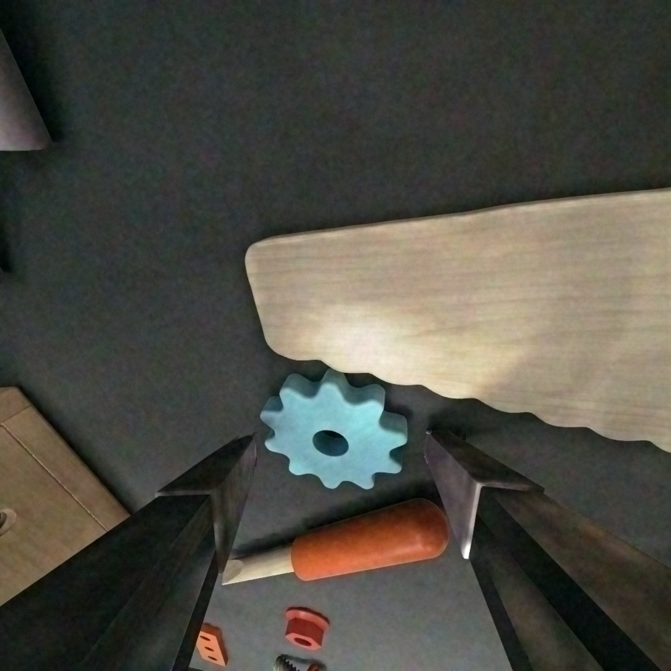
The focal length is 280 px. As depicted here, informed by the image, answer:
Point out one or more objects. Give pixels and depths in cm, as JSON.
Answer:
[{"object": "red nut", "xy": [297, 632], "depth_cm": 19.8}, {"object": "toy saw", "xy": [589, 301], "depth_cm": 6.4}, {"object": "orange handled screwdriver", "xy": [356, 547], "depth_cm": 11.7}, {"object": "orange strip", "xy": [215, 652], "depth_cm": 30.2}, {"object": "blue gear", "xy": [347, 457], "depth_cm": 10.2}]

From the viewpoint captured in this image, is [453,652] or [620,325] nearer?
[620,325]

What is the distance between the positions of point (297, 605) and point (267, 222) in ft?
0.865

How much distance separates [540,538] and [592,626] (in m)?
0.012

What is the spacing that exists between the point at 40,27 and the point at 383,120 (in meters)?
0.084

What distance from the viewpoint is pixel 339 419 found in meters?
0.094

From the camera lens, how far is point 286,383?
0.314ft

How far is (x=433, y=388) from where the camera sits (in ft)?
0.273

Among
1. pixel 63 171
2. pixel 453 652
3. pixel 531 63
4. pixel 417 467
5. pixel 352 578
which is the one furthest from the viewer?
pixel 453 652

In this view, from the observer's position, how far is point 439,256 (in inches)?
2.58

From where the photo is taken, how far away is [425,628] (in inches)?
7.13

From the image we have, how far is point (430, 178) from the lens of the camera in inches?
2.54

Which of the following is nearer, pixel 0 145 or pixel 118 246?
pixel 0 145

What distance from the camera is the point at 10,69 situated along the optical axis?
6.4cm

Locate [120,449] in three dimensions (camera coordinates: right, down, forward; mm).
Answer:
(-115, 61, 151)

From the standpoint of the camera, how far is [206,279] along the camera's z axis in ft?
0.294

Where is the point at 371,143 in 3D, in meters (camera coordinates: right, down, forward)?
(0.008, -0.044, 0.064)

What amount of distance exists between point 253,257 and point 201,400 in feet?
0.241
